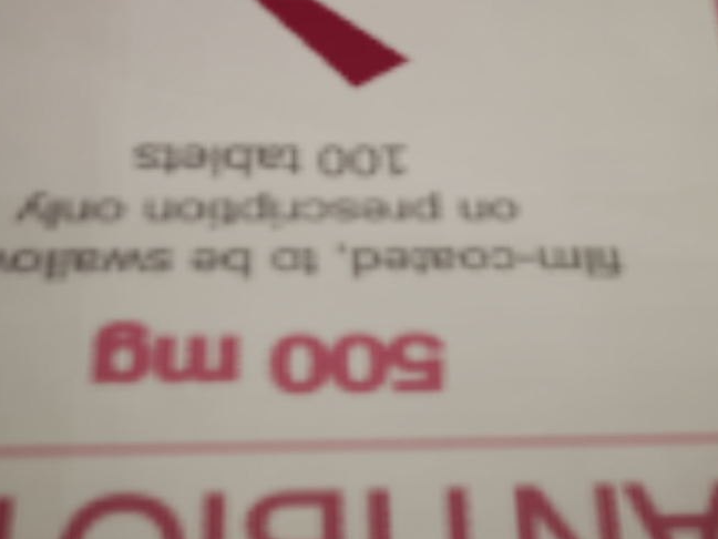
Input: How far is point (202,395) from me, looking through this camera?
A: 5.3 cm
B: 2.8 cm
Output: A
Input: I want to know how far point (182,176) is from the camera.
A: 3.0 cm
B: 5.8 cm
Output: B
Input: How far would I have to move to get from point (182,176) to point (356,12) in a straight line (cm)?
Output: 1.7 cm
